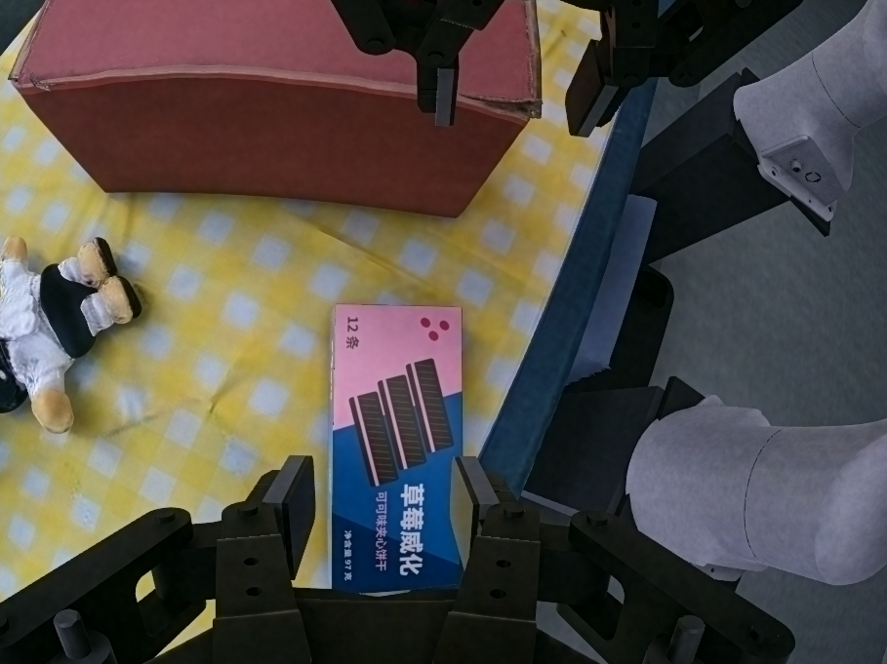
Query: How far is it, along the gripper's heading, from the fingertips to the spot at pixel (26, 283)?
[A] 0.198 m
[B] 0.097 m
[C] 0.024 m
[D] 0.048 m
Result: A
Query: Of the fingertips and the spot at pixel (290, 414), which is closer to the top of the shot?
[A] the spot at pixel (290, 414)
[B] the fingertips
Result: A
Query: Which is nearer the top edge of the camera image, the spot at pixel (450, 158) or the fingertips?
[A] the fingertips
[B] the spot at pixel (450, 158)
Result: B
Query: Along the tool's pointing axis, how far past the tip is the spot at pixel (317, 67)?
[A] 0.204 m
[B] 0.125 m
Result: B
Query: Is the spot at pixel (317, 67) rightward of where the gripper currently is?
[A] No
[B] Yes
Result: A
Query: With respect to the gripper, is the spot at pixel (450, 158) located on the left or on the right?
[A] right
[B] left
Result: A
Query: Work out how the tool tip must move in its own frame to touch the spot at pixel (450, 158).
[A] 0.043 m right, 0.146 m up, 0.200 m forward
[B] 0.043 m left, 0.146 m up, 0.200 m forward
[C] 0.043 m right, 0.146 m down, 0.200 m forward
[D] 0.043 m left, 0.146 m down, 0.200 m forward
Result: A
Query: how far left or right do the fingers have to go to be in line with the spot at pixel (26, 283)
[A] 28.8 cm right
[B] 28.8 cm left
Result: B
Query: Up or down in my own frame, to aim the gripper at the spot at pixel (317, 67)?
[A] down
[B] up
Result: B
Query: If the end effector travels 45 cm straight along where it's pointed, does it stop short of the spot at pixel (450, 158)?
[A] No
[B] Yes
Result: A
